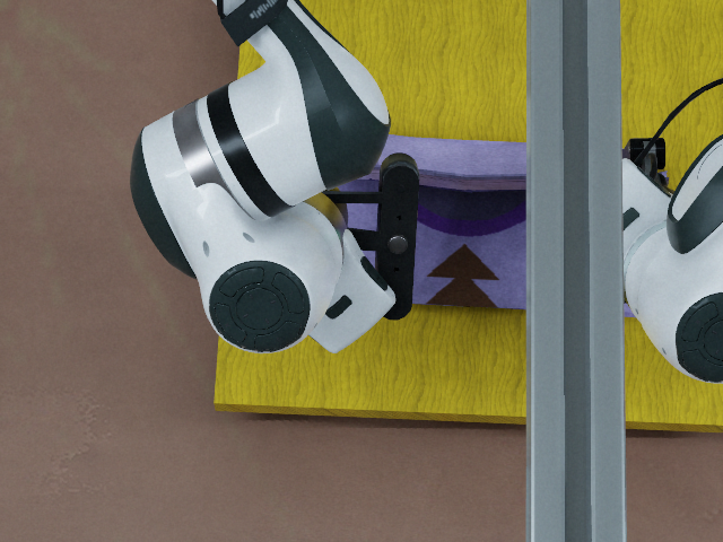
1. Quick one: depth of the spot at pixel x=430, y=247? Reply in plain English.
It's 236 cm away.
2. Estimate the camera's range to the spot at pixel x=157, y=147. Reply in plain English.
Depth: 194 cm.
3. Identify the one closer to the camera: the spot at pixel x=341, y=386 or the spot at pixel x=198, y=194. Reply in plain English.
The spot at pixel x=198, y=194 sits closer.
